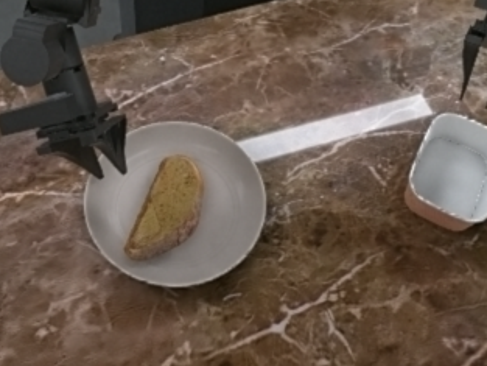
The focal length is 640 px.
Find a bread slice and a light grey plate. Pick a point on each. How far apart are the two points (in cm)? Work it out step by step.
Bread slice: at (178, 189), depth ≈ 89.6 cm
Light grey plate: at (114, 206), depth ≈ 91.0 cm
Gap across the image ≈ 9.4 cm
Depth gap = 91.0 - 89.6 = 1.4 cm
Distance = √(gap across the image² + depth gap²) = √(9.4² + 1.4²) = 9.5 cm
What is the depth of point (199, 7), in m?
1.270
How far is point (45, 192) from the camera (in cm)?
92.7
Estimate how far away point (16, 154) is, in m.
0.958
